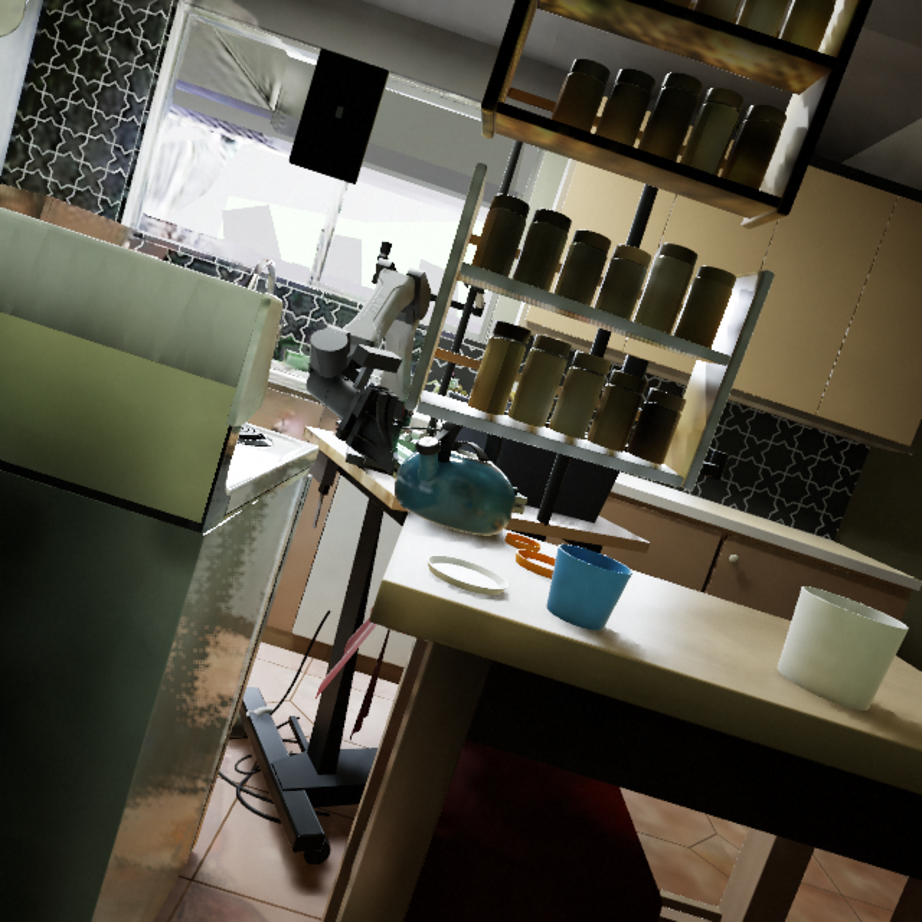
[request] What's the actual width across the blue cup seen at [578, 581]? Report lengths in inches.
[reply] 3.2
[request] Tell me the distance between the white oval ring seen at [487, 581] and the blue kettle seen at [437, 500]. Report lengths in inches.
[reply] 9.8
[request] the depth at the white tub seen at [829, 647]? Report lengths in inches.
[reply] 34.8
